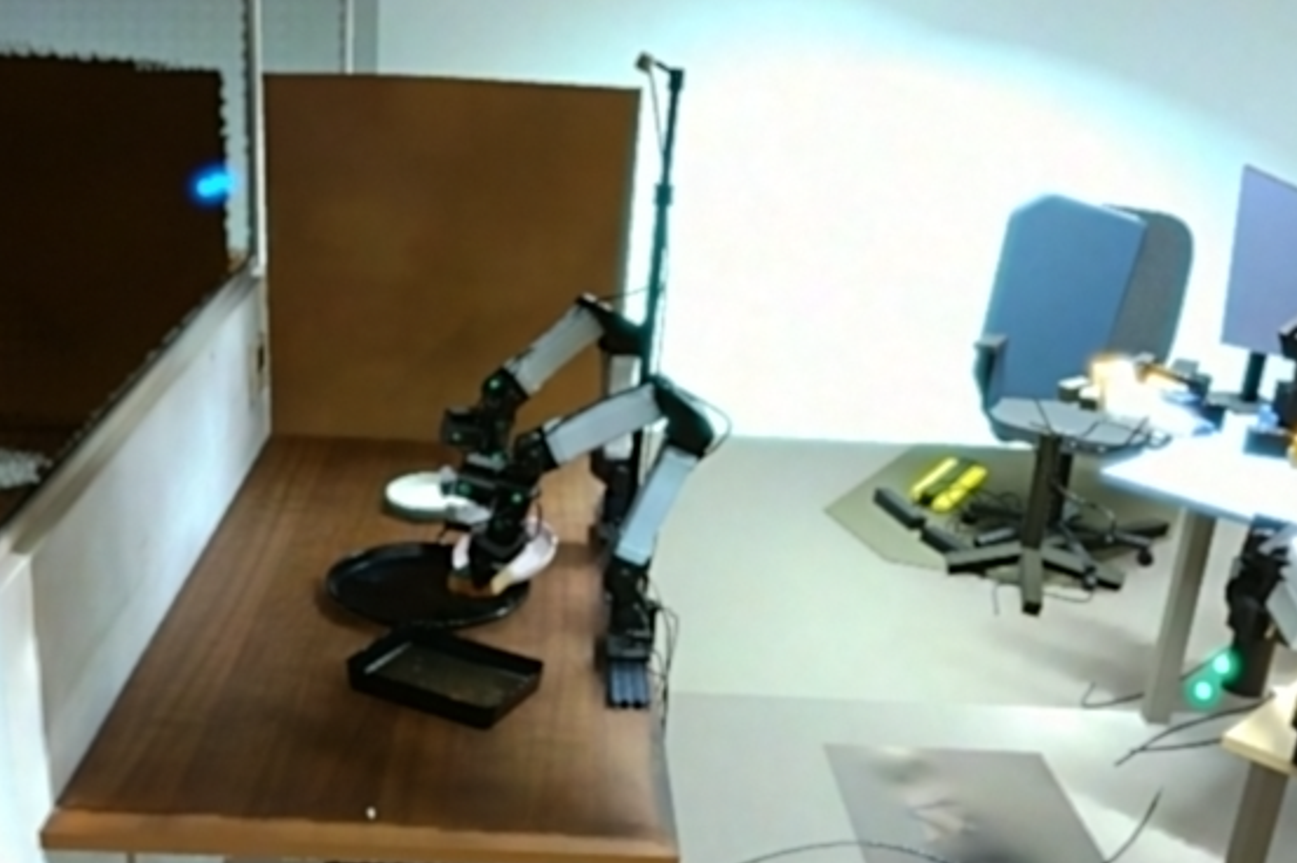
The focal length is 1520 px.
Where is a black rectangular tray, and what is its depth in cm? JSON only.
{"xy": [474, 692], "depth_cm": 230.6}
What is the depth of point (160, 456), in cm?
244.2
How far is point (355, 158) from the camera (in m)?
3.187
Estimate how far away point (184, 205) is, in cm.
267.2
